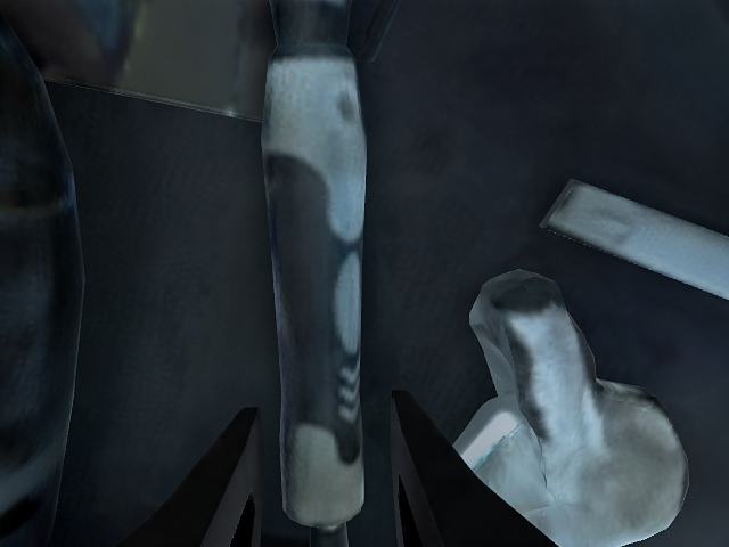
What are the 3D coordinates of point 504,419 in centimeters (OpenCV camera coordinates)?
(2.4, 2.6, 10.6)

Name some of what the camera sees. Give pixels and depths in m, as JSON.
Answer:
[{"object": "plastic spudger", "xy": [623, 238], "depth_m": 0.107}, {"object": "precision screwdriver", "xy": [301, 113], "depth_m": 0.093}]

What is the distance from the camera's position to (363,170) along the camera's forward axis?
0.101 meters

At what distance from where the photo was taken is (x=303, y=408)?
0.106 metres

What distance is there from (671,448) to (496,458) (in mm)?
31

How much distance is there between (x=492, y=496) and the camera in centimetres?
7.3

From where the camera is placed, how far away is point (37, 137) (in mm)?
84

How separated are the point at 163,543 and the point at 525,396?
54 mm

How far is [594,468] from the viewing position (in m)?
0.102

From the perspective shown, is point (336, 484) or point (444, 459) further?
point (336, 484)

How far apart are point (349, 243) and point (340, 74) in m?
0.027

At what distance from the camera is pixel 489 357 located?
4.60 inches

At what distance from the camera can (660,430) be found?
0.104 m

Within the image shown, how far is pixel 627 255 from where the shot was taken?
0.353 ft

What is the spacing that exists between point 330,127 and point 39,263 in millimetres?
47

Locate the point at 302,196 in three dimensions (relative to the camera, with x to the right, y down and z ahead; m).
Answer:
(-0.010, -0.012, 0.096)

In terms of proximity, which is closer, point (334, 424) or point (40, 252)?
point (40, 252)
